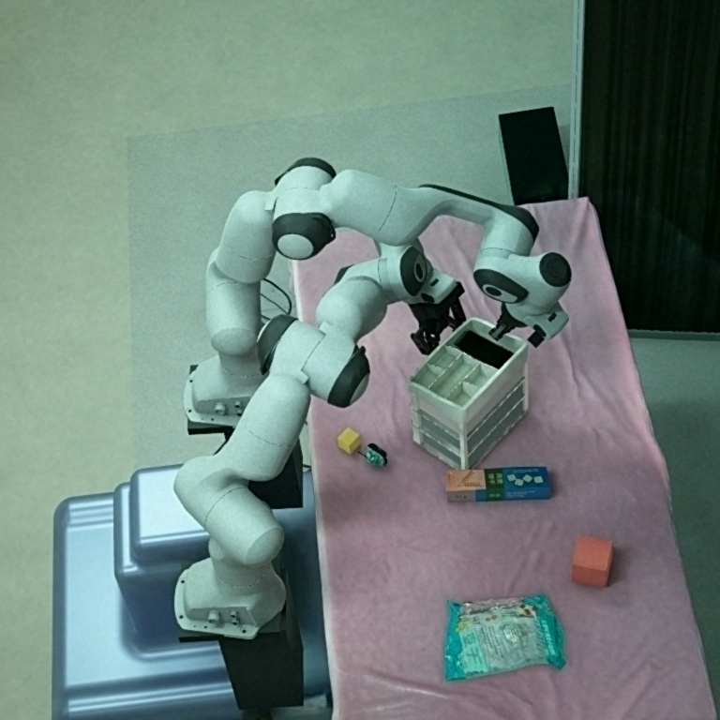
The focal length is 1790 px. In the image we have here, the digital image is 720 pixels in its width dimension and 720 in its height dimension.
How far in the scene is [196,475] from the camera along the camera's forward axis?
3.311 metres

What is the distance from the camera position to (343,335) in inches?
128.45

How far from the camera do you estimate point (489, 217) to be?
343.4 cm

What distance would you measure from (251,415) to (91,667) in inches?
40.82

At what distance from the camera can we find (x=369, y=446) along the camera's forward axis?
377.2 cm

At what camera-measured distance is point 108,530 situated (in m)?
4.175

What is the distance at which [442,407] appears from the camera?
3.606 metres

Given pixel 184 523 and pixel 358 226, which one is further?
pixel 184 523

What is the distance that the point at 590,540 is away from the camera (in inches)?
139.98

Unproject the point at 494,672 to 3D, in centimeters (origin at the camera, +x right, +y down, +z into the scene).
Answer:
(26.1, 60.8, 347.6)

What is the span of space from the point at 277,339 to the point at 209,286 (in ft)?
1.382

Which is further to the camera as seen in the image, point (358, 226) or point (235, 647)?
point (235, 647)

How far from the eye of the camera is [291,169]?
3411 mm

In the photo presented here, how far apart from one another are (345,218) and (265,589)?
29.46 inches

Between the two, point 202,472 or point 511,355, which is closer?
point 202,472

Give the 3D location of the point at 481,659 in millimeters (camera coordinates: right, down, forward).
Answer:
(236, 582, 3476)

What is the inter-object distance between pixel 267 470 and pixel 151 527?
0.571m

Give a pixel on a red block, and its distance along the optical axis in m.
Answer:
(585,567), 3.523 m
